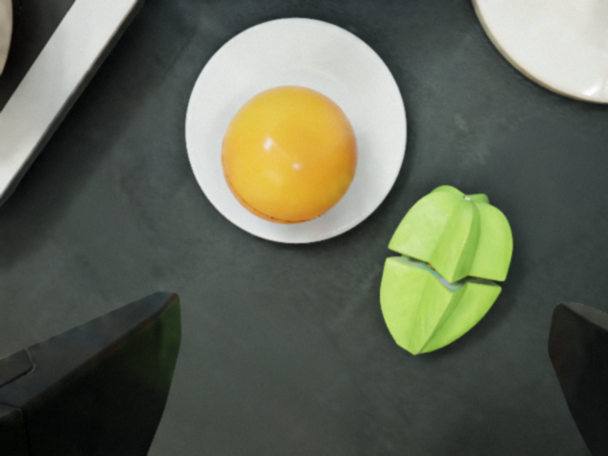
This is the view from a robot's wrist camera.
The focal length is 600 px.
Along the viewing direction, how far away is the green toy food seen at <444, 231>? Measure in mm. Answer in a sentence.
The photo places the green toy food seen at <444, 231> at a depth of 250 mm.
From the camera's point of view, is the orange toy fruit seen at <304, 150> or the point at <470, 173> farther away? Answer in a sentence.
Of the point at <470, 173> and the orange toy fruit seen at <304, 150>, the more distant from the viewpoint is the point at <470, 173>.
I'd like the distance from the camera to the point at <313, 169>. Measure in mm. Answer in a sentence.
Along the camera's viewing axis, the point at <313, 169> is 227 mm out.
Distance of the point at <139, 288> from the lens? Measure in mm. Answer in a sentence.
The z-distance from the camera to the point at <139, 288> is 306 mm.
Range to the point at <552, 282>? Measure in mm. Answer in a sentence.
The point at <552, 282> appears at a camera distance of 284 mm.
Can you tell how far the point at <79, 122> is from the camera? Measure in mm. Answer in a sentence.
Looking through the camera, the point at <79, 122> is about 294 mm away.
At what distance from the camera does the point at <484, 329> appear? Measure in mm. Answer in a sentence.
The camera sees the point at <484, 329> at a depth of 291 mm.
